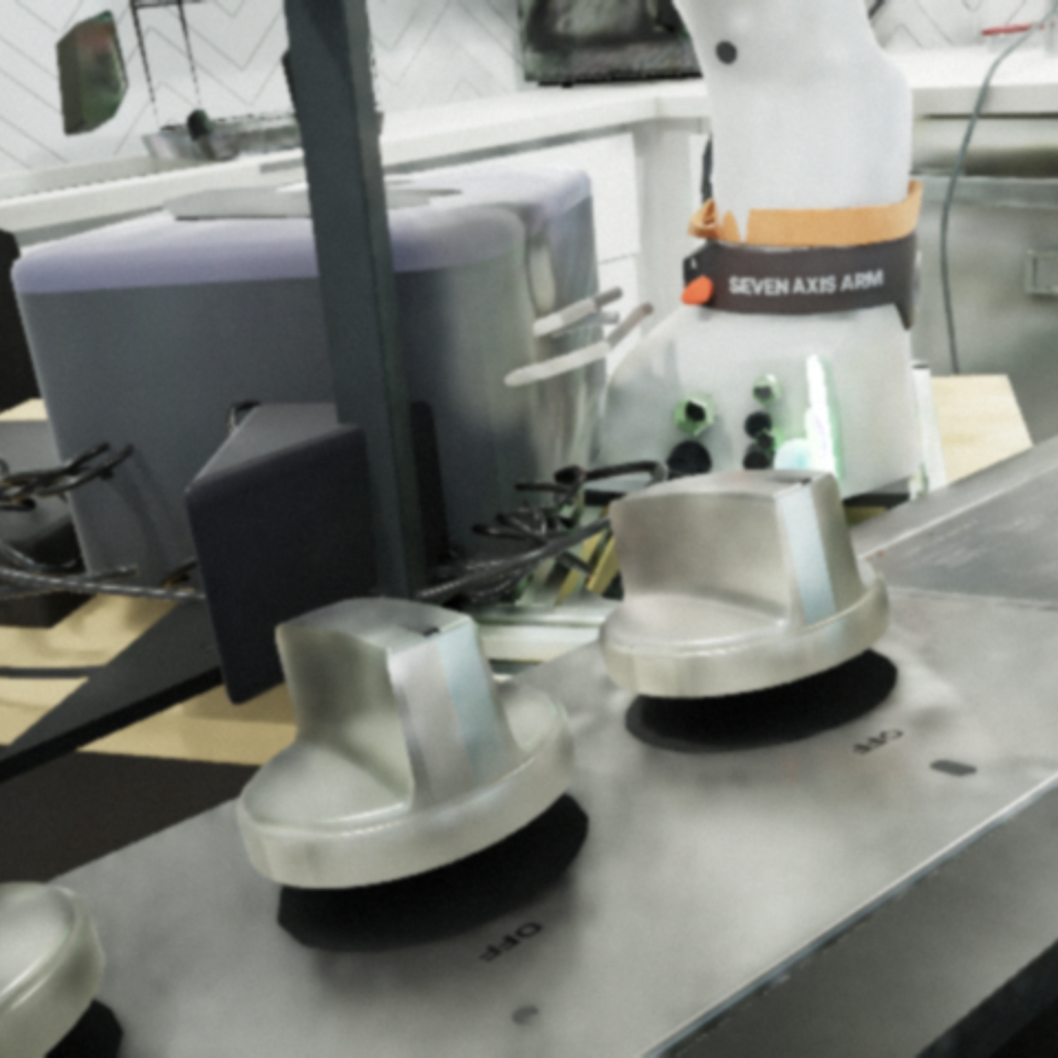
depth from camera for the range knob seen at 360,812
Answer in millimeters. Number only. 157
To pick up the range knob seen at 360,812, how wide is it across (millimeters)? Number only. 47
